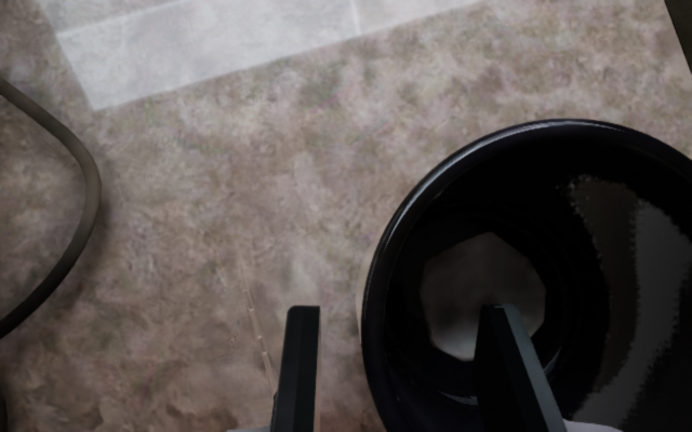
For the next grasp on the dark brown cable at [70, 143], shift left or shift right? left
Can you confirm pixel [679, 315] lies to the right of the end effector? Yes.
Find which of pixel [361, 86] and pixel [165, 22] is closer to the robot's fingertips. pixel [361, 86]
